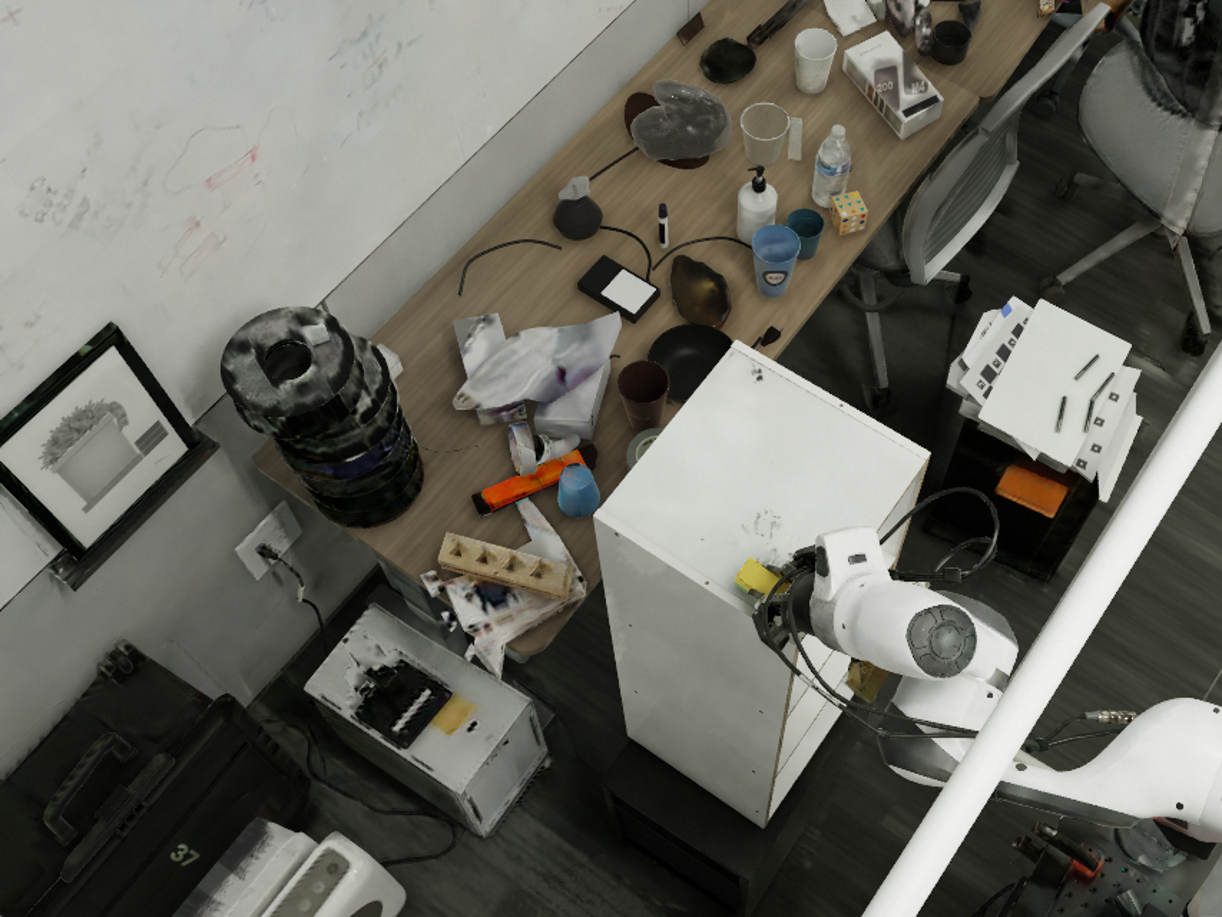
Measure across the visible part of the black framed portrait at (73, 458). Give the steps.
Actual span ≈ 26.3 cm
Edge pixels: (24, 508), (155, 378)
Span in pixels = sqrt((155 - 24)^2 + (508 - 378)^2) = 185 px
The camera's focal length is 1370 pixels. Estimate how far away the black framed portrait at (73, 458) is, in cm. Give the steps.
Distance = focal length * actual span / span in pixels = 1370 * 26.3 / 185 = 194.8 cm
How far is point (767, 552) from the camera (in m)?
1.640
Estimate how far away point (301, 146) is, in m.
2.112
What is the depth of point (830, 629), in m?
1.368
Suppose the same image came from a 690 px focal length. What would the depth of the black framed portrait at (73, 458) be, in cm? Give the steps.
Distance = focal length * actual span / span in pixels = 690 * 26.3 / 185 = 98.1 cm
